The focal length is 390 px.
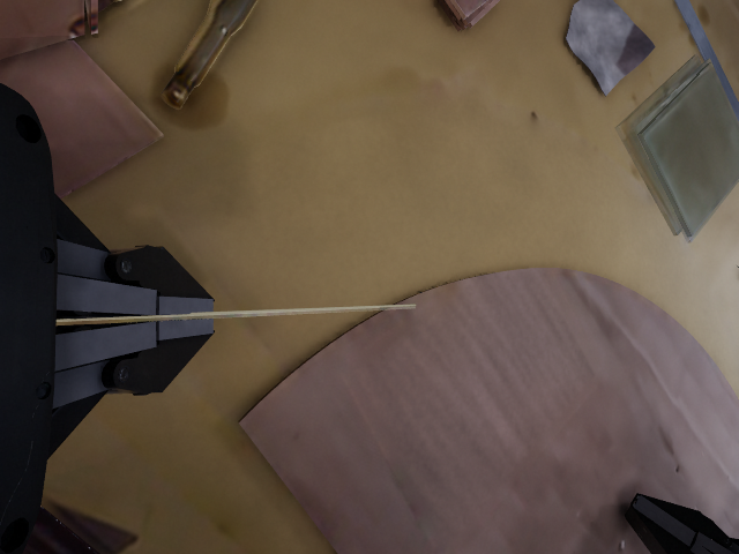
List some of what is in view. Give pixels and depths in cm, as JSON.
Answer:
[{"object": "glass cutter", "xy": [191, 65], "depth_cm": 19.8}]

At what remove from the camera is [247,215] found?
0.217 m

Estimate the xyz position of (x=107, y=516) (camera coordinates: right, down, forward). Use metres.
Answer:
(-0.121, 0.111, 0.179)

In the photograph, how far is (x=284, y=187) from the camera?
228 mm

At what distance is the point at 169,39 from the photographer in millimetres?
209

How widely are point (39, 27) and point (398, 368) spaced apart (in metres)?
0.247

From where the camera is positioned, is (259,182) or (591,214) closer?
(259,182)

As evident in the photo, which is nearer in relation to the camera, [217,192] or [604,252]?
[217,192]

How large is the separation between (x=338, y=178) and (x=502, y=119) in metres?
0.152

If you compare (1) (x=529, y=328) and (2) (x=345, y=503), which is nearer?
(2) (x=345, y=503)

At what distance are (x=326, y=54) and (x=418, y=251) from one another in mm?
139

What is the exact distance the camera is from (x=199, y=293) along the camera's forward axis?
15.0 cm

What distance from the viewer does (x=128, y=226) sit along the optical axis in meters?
0.193

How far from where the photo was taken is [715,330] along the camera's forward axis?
402 millimetres

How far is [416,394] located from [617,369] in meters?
0.197

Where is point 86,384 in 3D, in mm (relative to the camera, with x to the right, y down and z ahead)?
(-73, 28, 99)

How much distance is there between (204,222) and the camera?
0.682 feet

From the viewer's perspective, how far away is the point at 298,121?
0.235 metres
